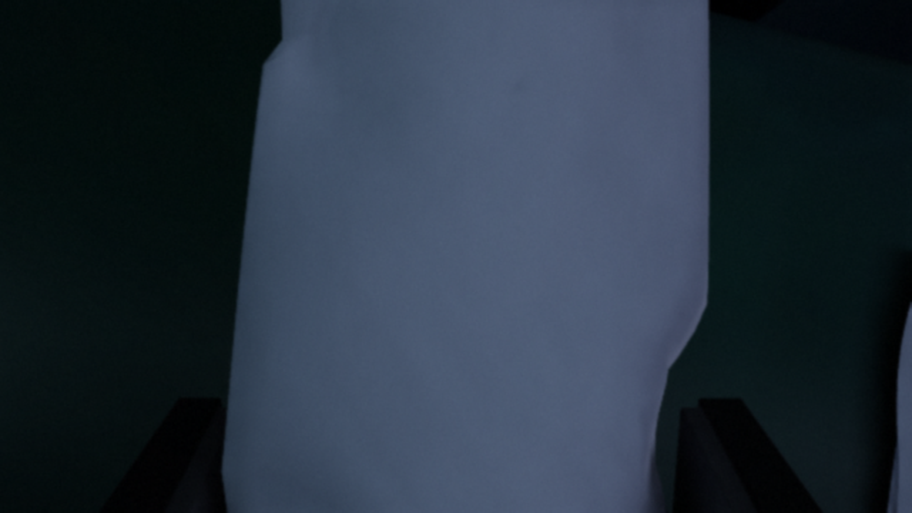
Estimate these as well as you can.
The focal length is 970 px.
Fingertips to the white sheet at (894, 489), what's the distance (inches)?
6.0 inches
